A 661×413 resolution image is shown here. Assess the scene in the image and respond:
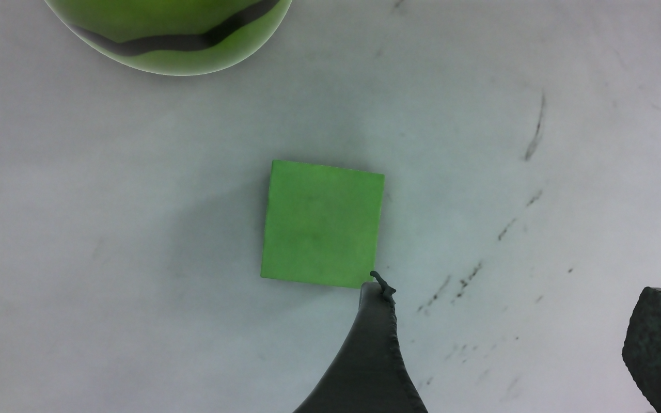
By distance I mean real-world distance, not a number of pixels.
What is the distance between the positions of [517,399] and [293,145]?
12.4 cm

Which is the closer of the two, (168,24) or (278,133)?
(168,24)

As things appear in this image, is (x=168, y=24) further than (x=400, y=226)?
No

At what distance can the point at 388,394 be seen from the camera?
6.7 cm

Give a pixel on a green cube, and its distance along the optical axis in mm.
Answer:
[334,230], 143 mm

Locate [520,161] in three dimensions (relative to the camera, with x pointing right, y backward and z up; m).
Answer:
(0.070, -0.177, 0.016)

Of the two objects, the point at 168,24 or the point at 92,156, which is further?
the point at 92,156

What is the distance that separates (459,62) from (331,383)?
140 millimetres

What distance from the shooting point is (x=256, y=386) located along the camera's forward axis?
17.6 cm

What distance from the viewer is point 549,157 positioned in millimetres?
177

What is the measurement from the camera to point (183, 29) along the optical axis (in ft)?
0.39

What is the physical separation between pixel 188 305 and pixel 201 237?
2.5 centimetres

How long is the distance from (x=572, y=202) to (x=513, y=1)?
0.08 meters

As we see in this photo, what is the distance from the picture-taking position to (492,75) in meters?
0.18

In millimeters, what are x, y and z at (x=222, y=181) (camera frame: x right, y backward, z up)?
(-39, -175, 9)

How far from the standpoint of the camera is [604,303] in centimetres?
17.8

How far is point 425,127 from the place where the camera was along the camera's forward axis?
6.94 inches

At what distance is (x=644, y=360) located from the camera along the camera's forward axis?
112 mm
